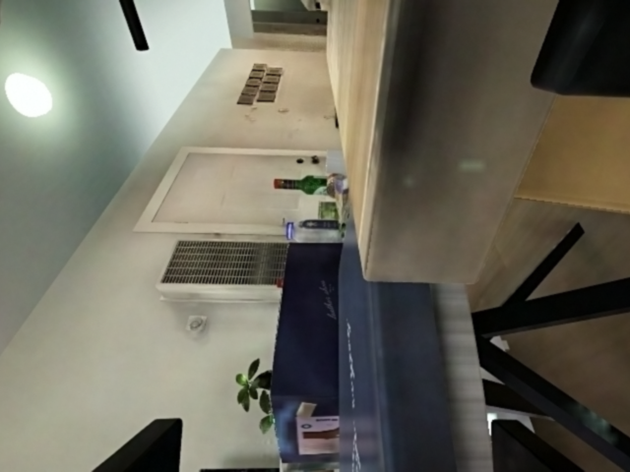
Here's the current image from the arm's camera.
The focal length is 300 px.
The forward offset of the surface at (x=437, y=455) from the gripper's fingertips along the gripper's pointing direction is 0.029m.
The lateral shift required before the jaws line up with the surface at (x=437, y=455) is 0.041m right.
Measured sideways from the fingers, the position of the surface at (x=307, y=381) is 0.030m left.
Seen from the camera, the surface at (x=307, y=381) lies at a depth of 0.397m.
